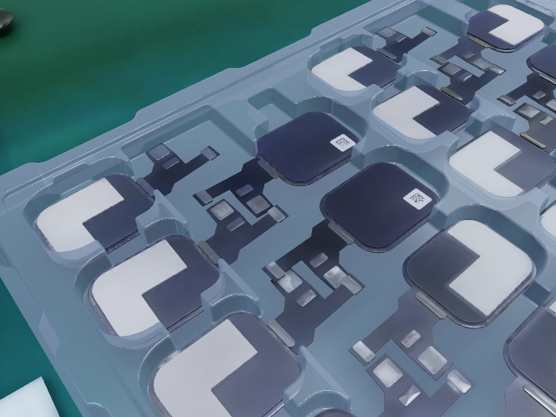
### between the point at (x=43, y=43) and the point at (x=27, y=378) which is further from camera
The point at (x=43, y=43) is further.

### Give me the range from the camera to the watch display @ (x=145, y=283). Roughly is fine.
I'd estimate 8 inches.

### From where the camera stands, is the point at (x=491, y=231) or the point at (x=237, y=376) closer?
That would be the point at (x=237, y=376).

### does the point at (x=56, y=152) sit closer to the lens than the point at (x=208, y=188) does
No.

### What's the distance from my viewpoint to the point at (x=255, y=166)? Roughly is fine.
10 inches, roughly.

